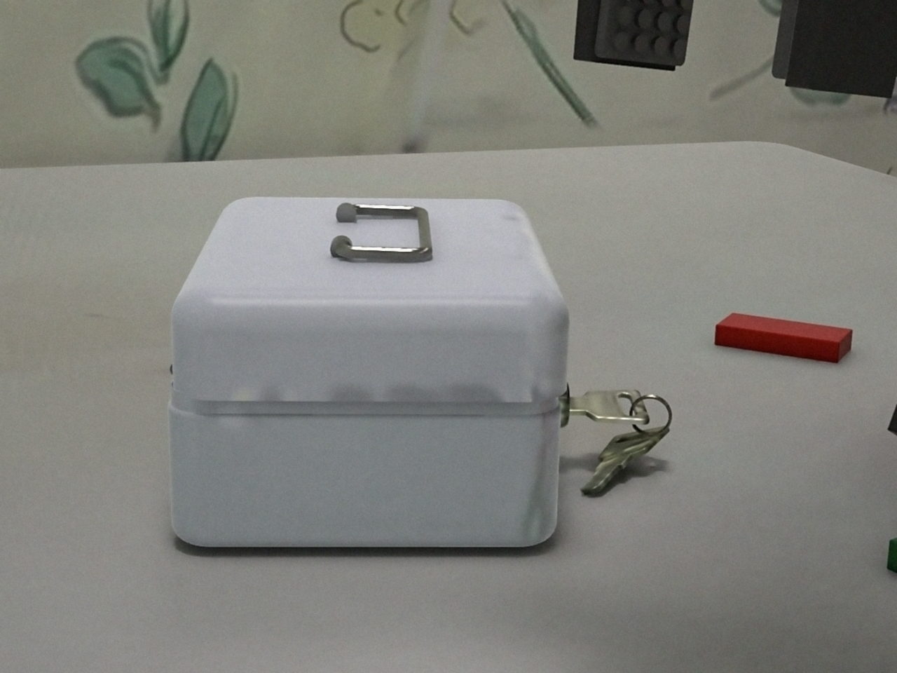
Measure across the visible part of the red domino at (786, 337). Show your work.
Physical size ≈ 4.5 cm
Edge pixels: (715, 327), (851, 347)
Size in the image = sqrt((851 - 715)^2 + (347 - 327)^2) = 137 px
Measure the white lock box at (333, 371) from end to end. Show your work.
Physical size ≈ 8.9 cm
Edge pixels: (170, 371), (567, 371)
Size in the image = 567 - 170 = 397 px
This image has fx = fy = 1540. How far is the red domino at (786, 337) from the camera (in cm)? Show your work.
Distance = focal length * physical size / size in the image = 1540 * 4.5 / 137 = 50.6 cm
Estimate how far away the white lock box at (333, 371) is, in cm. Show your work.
Distance = focal length * physical size / size in the image = 1540 * 8.9 / 397 = 34.5 cm
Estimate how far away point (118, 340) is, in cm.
52.2
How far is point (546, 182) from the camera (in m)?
0.824
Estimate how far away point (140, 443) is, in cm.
42.6
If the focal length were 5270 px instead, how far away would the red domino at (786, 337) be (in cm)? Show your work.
Distance = focal length * physical size / size in the image = 5270 * 4.5 / 137 = 173.1 cm
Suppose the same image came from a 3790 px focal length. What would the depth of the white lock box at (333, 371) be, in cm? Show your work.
Distance = focal length * physical size / size in the image = 3790 * 8.9 / 397 = 85.0 cm
